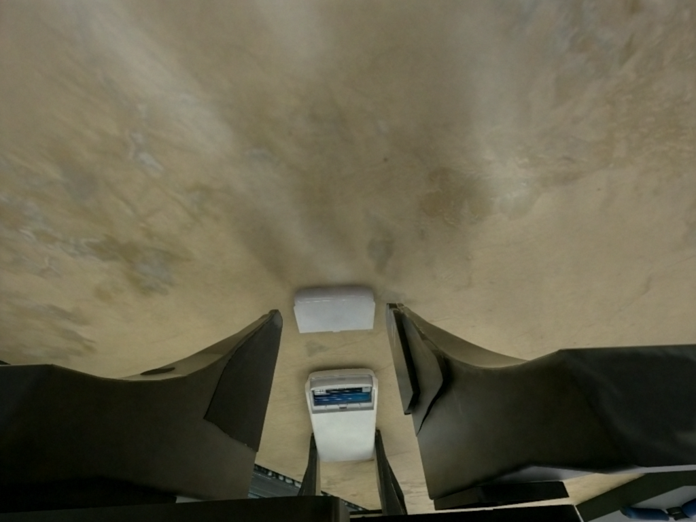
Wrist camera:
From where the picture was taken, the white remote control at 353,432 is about 238 mm away.
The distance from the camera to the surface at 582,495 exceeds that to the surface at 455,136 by 361 mm.
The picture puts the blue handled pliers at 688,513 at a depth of 428 mm.
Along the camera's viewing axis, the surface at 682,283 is 177 mm out.
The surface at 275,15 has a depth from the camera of 91 mm.
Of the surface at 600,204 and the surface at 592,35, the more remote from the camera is the surface at 600,204.
